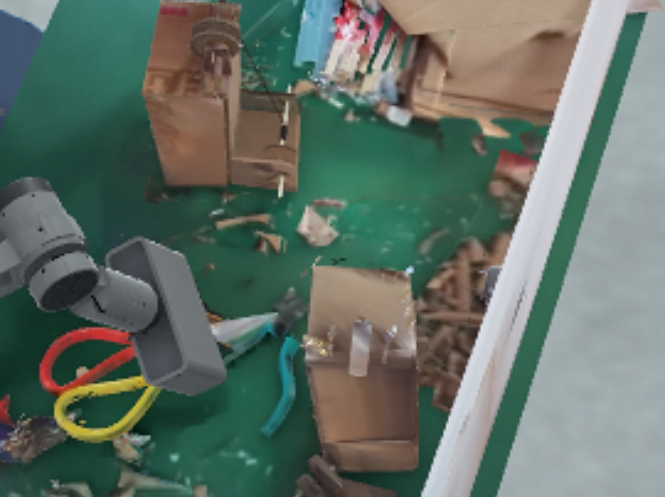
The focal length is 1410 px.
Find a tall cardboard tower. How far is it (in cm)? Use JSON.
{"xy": [373, 316], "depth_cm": 116.7}
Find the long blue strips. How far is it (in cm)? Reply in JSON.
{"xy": [314, 43], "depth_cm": 160.0}
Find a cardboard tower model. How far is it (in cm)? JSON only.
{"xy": [237, 126], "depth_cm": 155.6}
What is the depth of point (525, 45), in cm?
157.1
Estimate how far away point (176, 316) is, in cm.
127.4
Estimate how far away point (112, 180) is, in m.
1.571
